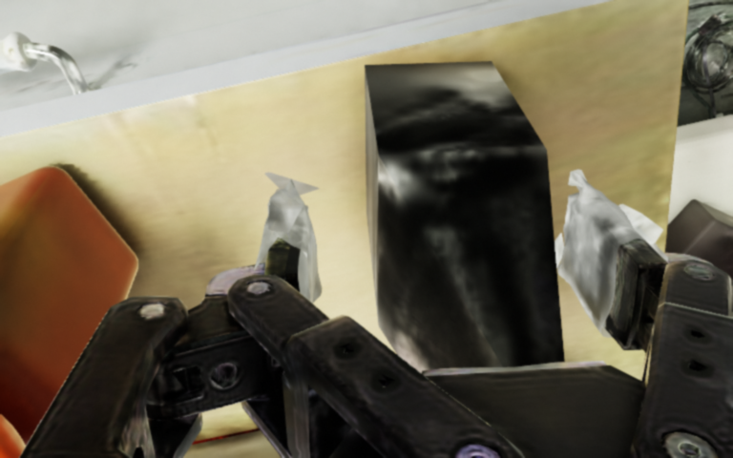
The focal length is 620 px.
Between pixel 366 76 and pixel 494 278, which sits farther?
pixel 366 76

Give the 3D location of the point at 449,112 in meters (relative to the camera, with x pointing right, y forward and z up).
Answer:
(0.024, 0.182, 0.034)

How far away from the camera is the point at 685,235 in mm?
460

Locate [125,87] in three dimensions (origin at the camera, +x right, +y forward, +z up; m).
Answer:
(-0.092, 0.238, 0.054)

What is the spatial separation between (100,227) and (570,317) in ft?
0.680

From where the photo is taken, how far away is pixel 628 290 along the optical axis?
0.135m

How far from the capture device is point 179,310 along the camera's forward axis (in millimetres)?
108

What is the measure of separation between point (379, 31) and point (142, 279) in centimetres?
14.1

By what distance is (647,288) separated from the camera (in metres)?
0.129

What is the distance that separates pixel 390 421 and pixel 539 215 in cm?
9.5

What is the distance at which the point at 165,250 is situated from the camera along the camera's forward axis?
0.255 metres

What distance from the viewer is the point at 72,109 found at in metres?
0.230

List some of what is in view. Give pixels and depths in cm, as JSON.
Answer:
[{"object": "black angular block", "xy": [474, 194], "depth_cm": 16.0}]

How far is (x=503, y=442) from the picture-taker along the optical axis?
0.246ft

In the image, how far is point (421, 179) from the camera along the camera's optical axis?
0.160 metres

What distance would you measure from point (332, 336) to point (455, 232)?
0.231 ft

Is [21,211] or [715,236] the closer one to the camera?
[21,211]

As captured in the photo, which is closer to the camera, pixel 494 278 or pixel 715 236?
pixel 494 278
